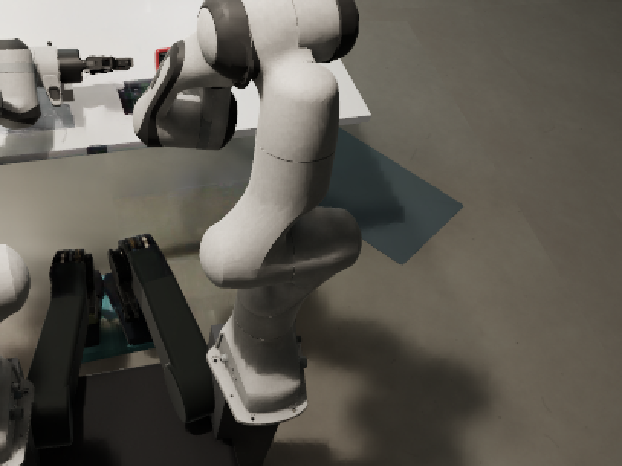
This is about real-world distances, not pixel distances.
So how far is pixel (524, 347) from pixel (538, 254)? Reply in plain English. distance from pixel (524, 347) to pixel (538, 254) is roughly 0.43 m
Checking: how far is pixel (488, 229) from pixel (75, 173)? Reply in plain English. Pixel (488, 229) and pixel (75, 173) are 1.51 m apart.
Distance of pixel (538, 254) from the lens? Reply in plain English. In camera coordinates, pixel (538, 254) has a depth of 2.56 m.
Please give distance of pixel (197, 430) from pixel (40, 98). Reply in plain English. A straight line from pixel (197, 430) to pixel (40, 98) would be 0.87 m long.
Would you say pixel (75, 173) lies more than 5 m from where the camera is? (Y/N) N
